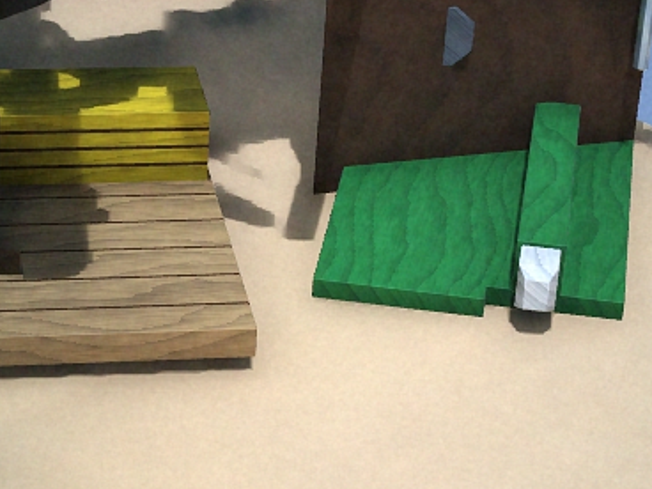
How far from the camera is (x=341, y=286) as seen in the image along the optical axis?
0.529m

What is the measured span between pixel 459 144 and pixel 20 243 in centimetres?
10.9

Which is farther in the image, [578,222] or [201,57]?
[201,57]

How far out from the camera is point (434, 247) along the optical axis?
21.43 inches

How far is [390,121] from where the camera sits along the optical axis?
0.572 m

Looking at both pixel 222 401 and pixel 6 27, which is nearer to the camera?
pixel 222 401

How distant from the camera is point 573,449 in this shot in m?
0.485

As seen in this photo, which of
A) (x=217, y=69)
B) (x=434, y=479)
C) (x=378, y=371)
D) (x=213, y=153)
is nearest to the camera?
(x=434, y=479)

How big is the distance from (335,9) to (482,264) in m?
0.064

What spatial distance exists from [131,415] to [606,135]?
15.5 cm

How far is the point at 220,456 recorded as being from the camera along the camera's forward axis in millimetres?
476

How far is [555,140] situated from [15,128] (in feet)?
0.381

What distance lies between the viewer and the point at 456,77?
57.2cm

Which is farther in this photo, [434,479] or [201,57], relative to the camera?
[201,57]

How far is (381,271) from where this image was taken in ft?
1.751

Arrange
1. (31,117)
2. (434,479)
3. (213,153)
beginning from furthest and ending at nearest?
(213,153) > (31,117) > (434,479)

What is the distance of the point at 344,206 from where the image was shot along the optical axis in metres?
0.558

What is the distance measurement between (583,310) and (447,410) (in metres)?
0.050

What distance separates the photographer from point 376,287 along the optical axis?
0.529 meters

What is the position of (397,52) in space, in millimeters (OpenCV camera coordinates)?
(15, -41, 564)

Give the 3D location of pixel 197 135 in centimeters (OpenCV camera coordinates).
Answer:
(-2.7, -2.3, 55.1)

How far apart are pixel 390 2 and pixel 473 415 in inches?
4.18

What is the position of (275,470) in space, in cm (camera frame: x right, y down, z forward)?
(-0.9, 4.1, 47.3)
